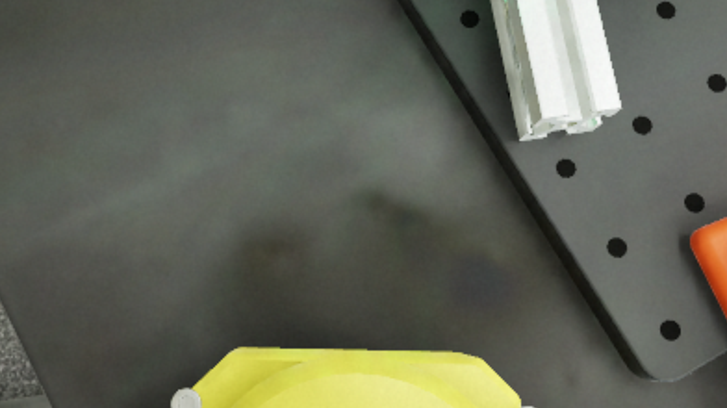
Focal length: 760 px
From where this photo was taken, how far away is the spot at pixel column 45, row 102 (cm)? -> 21.8
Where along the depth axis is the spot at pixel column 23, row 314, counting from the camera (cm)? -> 20.6
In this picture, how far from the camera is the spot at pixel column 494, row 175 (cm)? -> 22.4
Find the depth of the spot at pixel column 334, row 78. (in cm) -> 22.6
